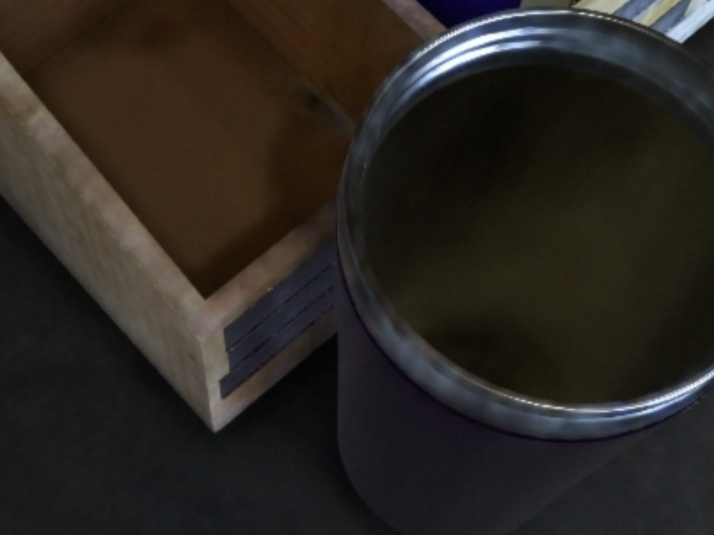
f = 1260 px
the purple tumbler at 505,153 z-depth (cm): 28.9
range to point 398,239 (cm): 30.5
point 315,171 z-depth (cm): 39.7
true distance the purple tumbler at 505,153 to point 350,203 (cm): 7.4
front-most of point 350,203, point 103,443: point 350,203
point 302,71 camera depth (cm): 40.5
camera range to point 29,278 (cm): 38.7
